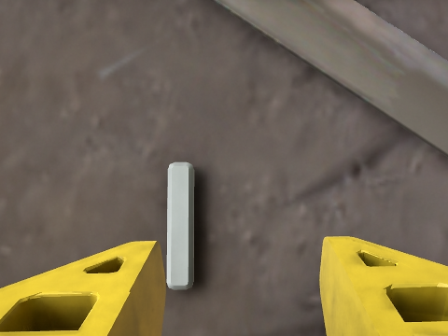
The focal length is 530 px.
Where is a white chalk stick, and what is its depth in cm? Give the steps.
Pixel: (179, 188)
Edge pixels: (180, 162), (180, 289)
Apparent size = 289 - 162 = 127 px
Actual size ~ 3.4 cm
Depth = focal length * actual size / apparent size = 530 * 3.4 / 127 = 14.2 cm
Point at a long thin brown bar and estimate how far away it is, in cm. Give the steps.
Pixel: (340, 34)
Edge pixels: (377, 110), (421, 44)
Apparent size = sqrt((421 - 377)**2 + (110 - 44)**2) = 79 px
Actual size ~ 2.4 cm
Depth = focal length * actual size / apparent size = 530 * 2.4 / 79 = 16.1 cm
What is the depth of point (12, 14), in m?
0.157
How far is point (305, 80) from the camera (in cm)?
15.6
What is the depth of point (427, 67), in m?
0.154
